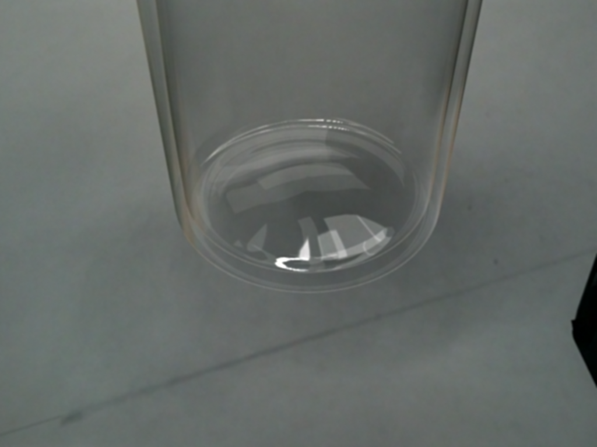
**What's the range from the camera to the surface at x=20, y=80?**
0.234 m

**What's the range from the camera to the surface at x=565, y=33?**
0.256 m

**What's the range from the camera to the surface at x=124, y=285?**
0.166 m

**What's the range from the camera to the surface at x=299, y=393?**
0.143 m

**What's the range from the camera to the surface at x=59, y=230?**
0.180 m

